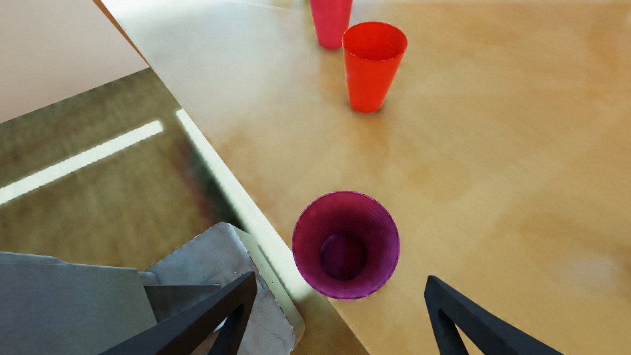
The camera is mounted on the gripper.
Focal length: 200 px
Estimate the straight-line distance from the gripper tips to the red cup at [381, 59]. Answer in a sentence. Right now, the red cup at [381, 59] is 11.8 inches from the gripper tips.
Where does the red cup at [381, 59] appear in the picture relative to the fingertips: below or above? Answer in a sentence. In the picture, the red cup at [381, 59] is above the fingertips.
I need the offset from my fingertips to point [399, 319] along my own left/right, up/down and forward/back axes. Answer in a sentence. Relative to the gripper's fingertips, point [399, 319] is positioned 2.3 inches right, 4.2 inches down and 2.3 inches forward.
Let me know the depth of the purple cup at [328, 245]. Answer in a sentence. In camera coordinates, the purple cup at [328, 245] has a depth of 8.9 inches.
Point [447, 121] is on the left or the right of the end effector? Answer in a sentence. Compared with the jaws, point [447, 121] is off to the right.
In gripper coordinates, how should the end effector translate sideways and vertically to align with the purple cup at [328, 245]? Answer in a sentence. Aligning the claw with the purple cup at [328, 245] in the gripper's own frame takes 0.5 inches left and 2.2 inches down.
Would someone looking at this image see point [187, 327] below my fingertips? Yes.
